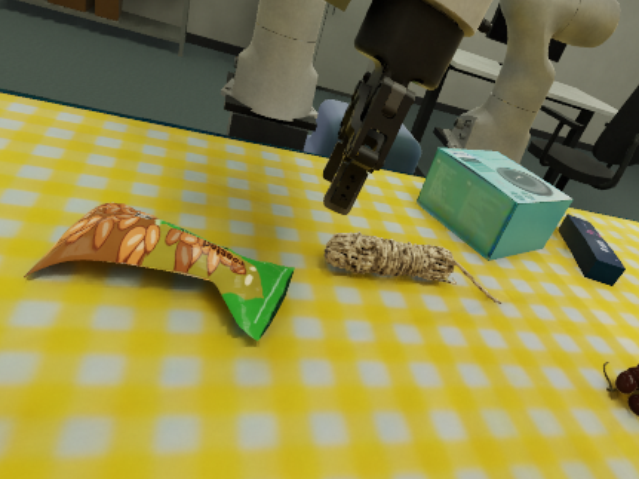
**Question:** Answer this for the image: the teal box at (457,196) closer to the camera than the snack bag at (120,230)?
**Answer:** no

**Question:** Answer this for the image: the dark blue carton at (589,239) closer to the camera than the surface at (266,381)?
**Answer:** no

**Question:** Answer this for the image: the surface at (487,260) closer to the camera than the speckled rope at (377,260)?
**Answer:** no

